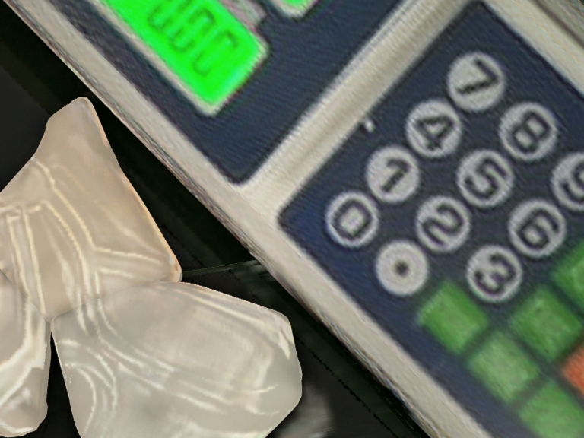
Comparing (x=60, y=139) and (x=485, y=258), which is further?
(x=60, y=139)

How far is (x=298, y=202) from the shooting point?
15.59 inches

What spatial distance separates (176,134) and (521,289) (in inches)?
3.83

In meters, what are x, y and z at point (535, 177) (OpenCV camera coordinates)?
(0.059, -0.010, 0.376)

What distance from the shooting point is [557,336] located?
380mm

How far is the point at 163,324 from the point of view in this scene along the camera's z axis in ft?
1.30

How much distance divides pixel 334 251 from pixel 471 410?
0.171 ft

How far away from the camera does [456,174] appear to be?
38.2cm

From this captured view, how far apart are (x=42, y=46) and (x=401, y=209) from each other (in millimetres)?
126

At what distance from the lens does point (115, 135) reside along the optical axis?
44.4 centimetres

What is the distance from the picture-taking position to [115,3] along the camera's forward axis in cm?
40.5

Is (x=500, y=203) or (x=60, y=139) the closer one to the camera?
(x=500, y=203)

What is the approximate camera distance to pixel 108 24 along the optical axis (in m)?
0.41

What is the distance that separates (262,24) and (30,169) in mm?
73

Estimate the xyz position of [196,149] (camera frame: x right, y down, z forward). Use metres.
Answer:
(-0.025, -0.018, 0.403)

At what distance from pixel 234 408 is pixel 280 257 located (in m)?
0.04

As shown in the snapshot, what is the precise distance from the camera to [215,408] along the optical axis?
1.274 feet

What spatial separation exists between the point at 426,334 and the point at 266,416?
0.04 metres

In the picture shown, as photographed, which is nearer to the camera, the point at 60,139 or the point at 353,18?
the point at 353,18

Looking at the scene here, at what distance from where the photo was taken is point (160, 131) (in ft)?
1.33

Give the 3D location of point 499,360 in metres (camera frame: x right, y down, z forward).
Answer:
(0.051, 0.035, 0.385)
